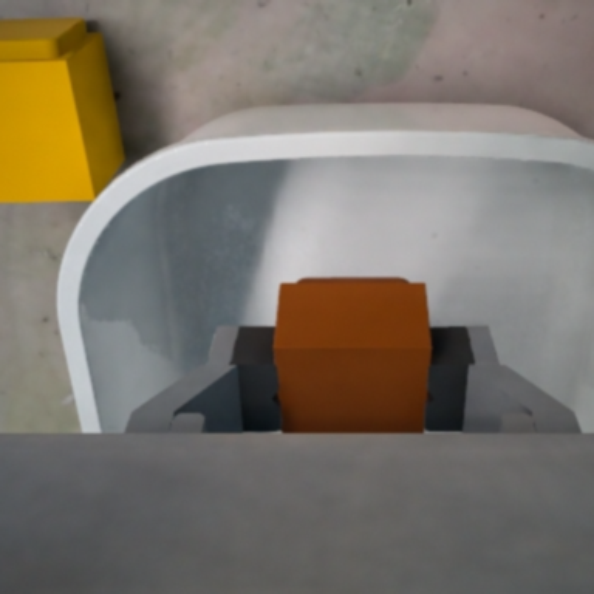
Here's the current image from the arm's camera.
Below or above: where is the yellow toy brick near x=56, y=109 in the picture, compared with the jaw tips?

above

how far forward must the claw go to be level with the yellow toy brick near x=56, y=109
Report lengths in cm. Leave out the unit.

5.2

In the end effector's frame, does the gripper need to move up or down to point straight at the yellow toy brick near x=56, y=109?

up

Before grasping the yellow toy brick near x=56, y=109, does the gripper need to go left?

yes

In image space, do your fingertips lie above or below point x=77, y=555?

above

